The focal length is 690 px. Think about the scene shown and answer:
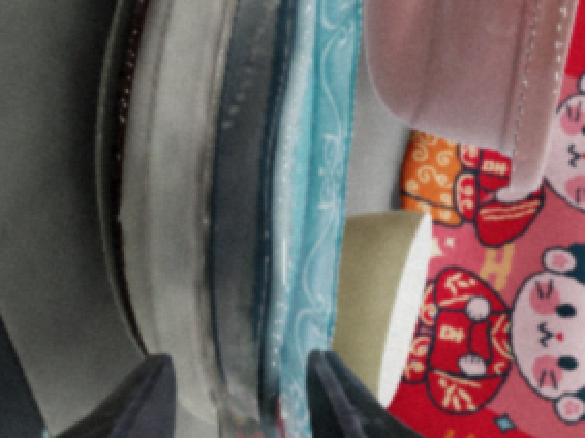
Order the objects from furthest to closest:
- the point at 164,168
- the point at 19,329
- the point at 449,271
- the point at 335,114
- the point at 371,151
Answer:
the point at 449,271
the point at 371,151
the point at 335,114
the point at 19,329
the point at 164,168

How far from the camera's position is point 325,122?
291 millimetres

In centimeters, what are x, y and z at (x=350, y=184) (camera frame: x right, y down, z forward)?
(4.1, -2.5, 50.4)

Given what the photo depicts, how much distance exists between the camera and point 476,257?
660mm

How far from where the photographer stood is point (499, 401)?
2.106ft

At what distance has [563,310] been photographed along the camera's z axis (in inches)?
24.82

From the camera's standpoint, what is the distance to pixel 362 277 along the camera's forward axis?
0.372 meters

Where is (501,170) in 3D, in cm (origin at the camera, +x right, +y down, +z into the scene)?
(19.5, -4.6, 67.4)

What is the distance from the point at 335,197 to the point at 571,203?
41.3cm

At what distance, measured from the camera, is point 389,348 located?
18.28 inches

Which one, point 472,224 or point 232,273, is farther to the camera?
point 472,224

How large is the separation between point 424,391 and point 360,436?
1.922 feet

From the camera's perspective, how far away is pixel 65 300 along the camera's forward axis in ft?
0.649

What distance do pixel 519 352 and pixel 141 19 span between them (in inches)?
22.22

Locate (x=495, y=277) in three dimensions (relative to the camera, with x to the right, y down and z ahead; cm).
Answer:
(18.5, 5.4, 65.6)

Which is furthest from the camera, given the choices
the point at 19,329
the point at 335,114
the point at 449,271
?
the point at 449,271

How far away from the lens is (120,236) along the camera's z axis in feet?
0.555

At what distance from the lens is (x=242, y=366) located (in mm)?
165

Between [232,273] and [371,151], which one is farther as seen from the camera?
[371,151]

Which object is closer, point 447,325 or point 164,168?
point 164,168

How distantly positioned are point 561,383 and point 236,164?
0.563 m

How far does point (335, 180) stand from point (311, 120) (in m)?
0.036

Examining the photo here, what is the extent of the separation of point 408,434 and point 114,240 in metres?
0.097
